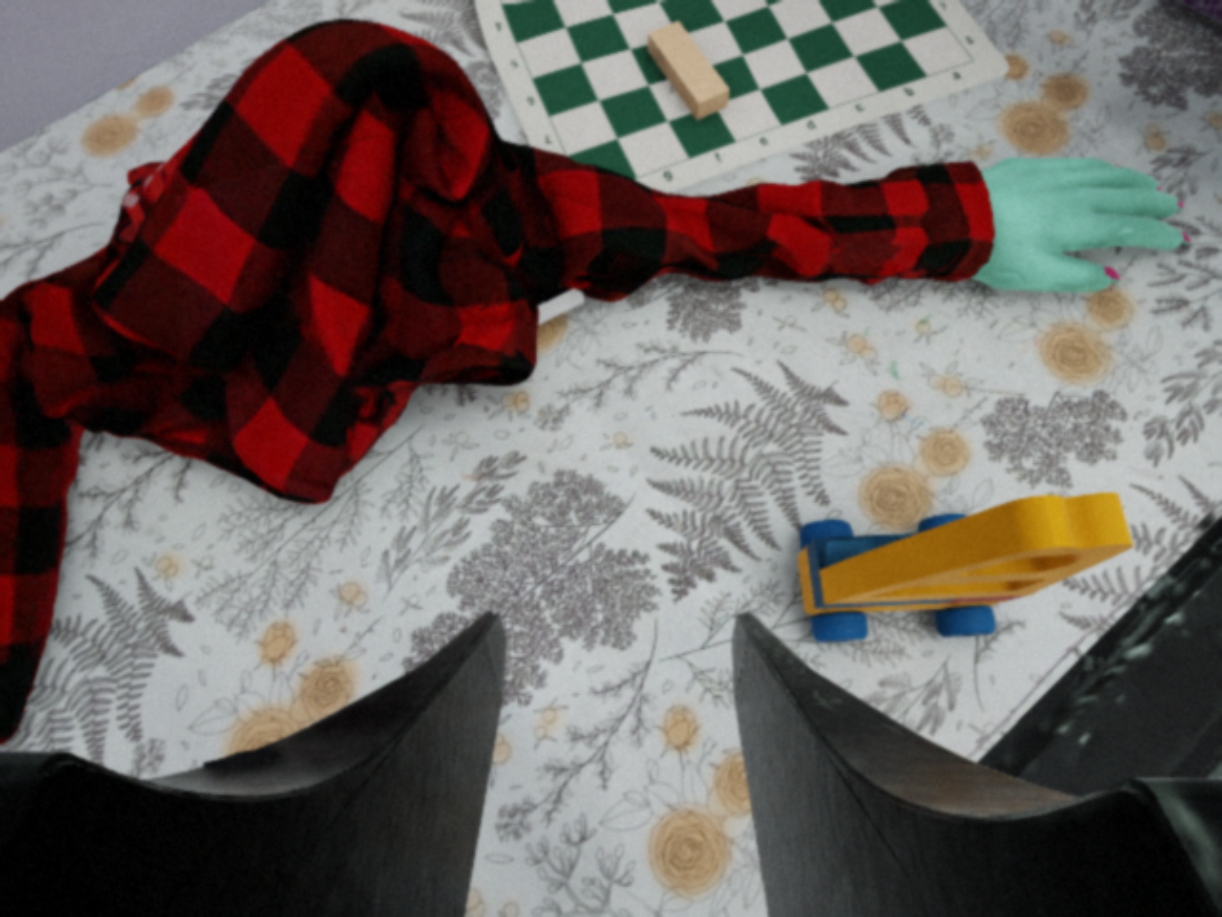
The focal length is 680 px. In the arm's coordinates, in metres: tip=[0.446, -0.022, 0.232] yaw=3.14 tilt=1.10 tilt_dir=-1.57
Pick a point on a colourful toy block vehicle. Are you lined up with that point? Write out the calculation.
Colourful toy block vehicle: at (976, 572)
Going straight down, the gripper lands at: (631, 658)
Offset right in the image ≈ 0.128 m
Offset up in the image ≈ 0.025 m
Image right, in the arm's axes = (cos(yaw), sin(yaw)) = (cos(3.14), sin(3.14)) = (-1.000, 0.002)
Image up, in the arm's axes = (-sin(yaw), cos(yaw)) = (-0.002, -1.000)
Move = offset right · image right + offset up · image up = 0.128 · (-1.000, 0.002) + 0.025 · (-0.002, -1.000) = (-0.128, -0.025) m
Target = tip + move = (0.446, -0.022) + (-0.128, -0.025) = (0.318, -0.047) m
Distance to move = √((-0.128)² + (-0.025)²) = 0.130 m
Lined up (within 0.02 m)? 0.130 ≥ 0.02, so no
